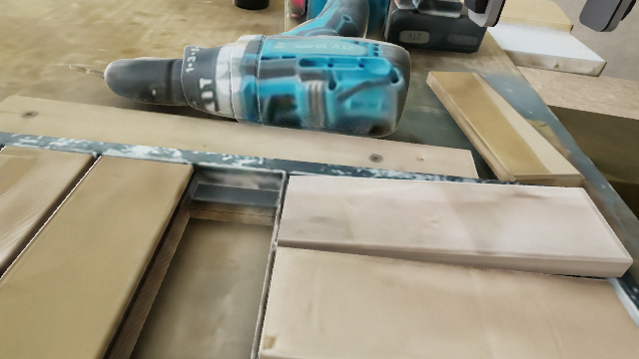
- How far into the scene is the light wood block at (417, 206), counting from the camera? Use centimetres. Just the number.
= 18.3
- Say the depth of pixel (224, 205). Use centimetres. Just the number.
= 19.5
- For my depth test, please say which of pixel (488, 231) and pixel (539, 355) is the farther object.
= pixel (488, 231)
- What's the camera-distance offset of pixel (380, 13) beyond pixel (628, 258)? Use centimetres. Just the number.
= 17.3
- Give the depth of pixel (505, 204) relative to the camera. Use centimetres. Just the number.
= 18.4
